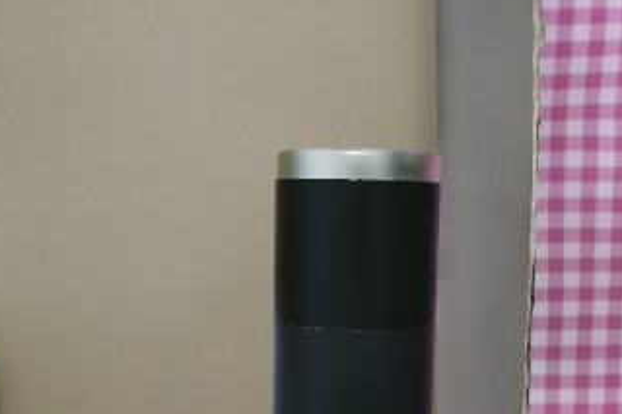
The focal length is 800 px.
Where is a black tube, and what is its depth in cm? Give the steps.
Pixel: (372, 245)
Opposite edges: (357, 147), (357, 329)
Apparent size = 329 - 147 = 182 px
Real size ≈ 2.1 cm
Distance = focal length · real size / apparent size = 800 · 2.1 / 182 = 9.2 cm
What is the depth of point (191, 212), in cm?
23.7
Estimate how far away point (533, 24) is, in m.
0.13
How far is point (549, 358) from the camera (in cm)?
24.2
